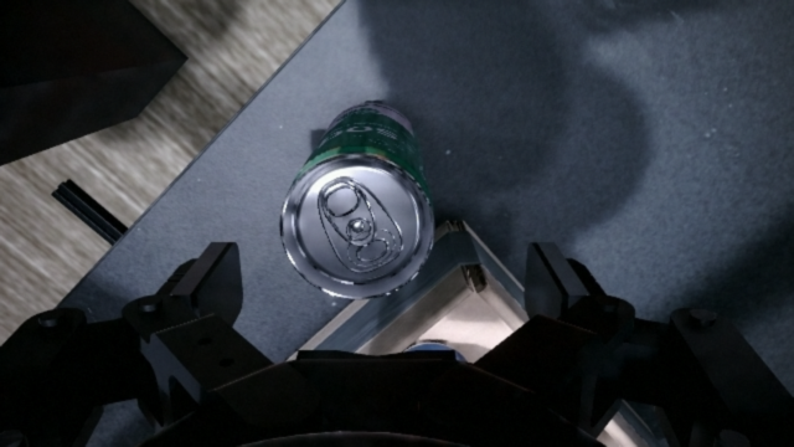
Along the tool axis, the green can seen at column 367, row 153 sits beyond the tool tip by 0.02 m.
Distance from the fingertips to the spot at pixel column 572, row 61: 0.19 m.
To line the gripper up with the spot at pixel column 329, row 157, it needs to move 0.02 m to the left.
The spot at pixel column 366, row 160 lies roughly 0.04 m from the fingertips.
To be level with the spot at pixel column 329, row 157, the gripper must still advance 0.02 m.
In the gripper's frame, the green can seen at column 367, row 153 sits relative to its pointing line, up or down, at 0.03 m up.
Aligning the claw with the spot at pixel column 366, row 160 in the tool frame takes 0.01 m to the left and 0.03 m up.
